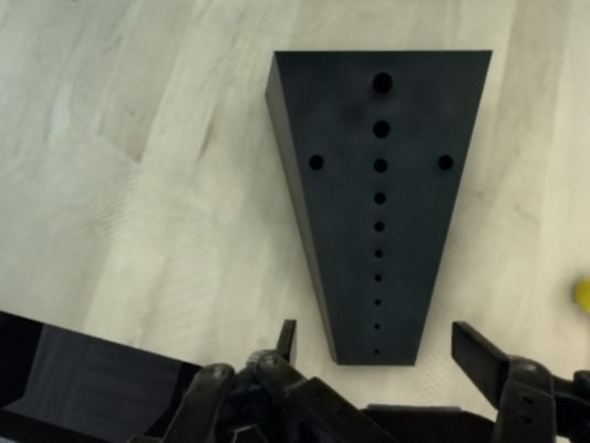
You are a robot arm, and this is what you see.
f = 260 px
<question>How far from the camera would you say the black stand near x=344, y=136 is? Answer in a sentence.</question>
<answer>I'd estimate 15.1 cm.</answer>
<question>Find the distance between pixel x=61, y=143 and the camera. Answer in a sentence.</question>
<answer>I'd say 20.6 cm.</answer>
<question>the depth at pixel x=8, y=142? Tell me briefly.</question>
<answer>Depth: 20.9 cm.</answer>
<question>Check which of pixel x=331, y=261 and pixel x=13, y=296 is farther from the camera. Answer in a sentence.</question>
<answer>The farther one is pixel x=13, y=296.</answer>
